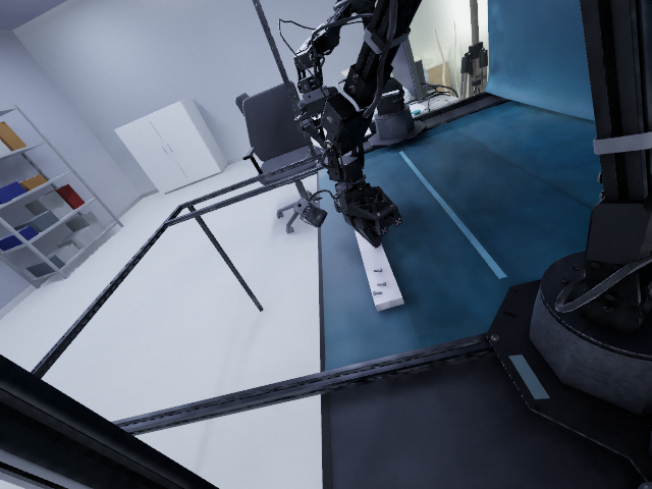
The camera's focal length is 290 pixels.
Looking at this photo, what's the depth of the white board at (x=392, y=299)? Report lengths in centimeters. Looks like 45.4 cm.
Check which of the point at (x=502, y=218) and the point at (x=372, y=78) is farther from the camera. The point at (x=502, y=218) is deeper.
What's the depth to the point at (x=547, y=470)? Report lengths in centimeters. The point at (x=547, y=470) sits about 25.8 cm away.
